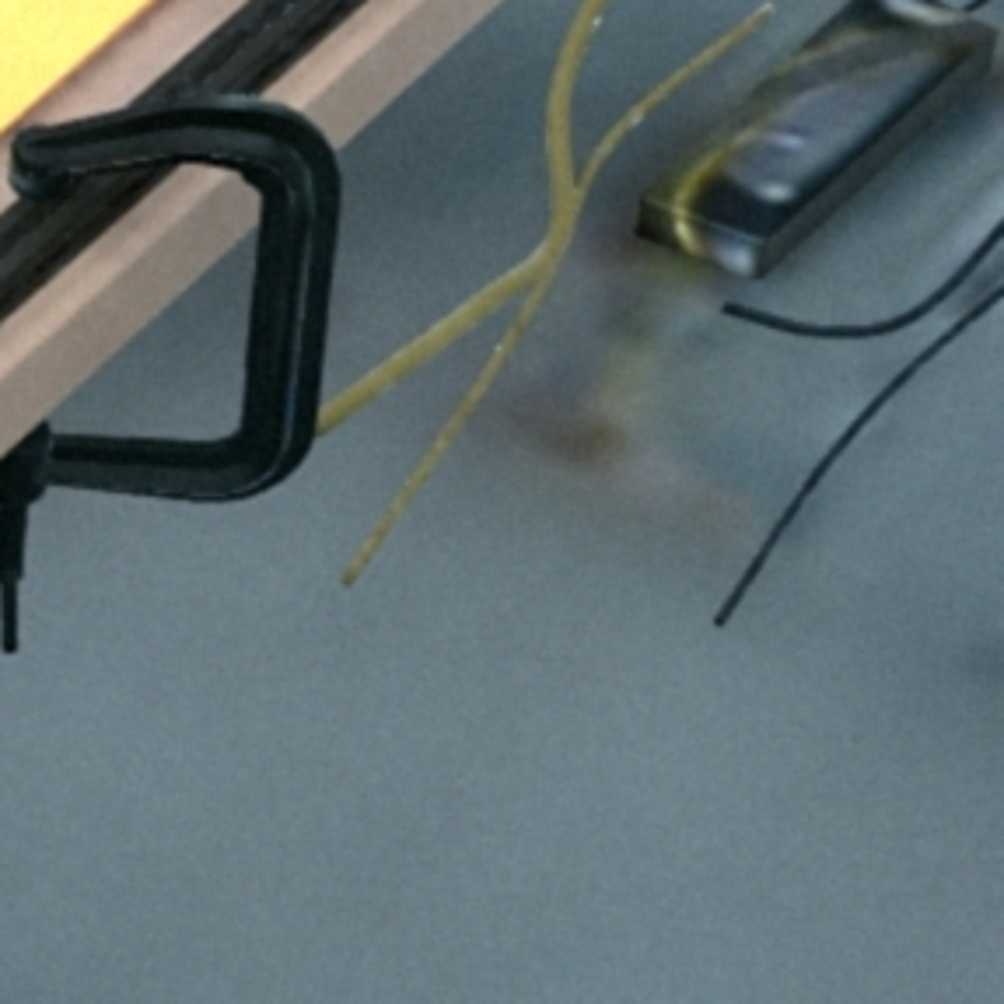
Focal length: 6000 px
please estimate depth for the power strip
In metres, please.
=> 3.15
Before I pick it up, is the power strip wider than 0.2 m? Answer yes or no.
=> No
